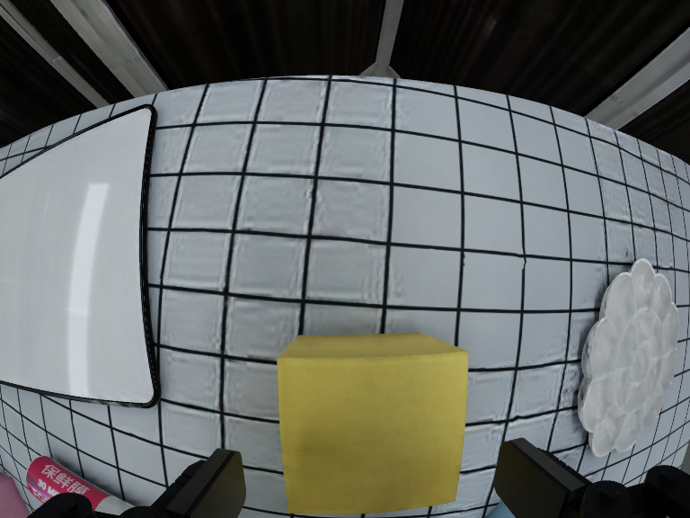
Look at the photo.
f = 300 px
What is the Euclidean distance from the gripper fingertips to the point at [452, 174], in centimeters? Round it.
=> It's 18 cm.
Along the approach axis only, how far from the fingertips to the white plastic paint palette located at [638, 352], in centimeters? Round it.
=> Estimated 9 cm.
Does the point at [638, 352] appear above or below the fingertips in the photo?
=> The point at [638, 352] appears above the fingertips in the photo.
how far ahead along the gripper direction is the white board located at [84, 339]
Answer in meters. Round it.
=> Something like 0.07 m.
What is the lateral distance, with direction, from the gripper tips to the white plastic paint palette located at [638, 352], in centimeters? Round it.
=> Should be 25 cm to the right.
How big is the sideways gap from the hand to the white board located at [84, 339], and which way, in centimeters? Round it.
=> Best guess: 20 cm to the left.
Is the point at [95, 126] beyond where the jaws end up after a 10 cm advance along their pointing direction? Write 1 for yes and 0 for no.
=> 0
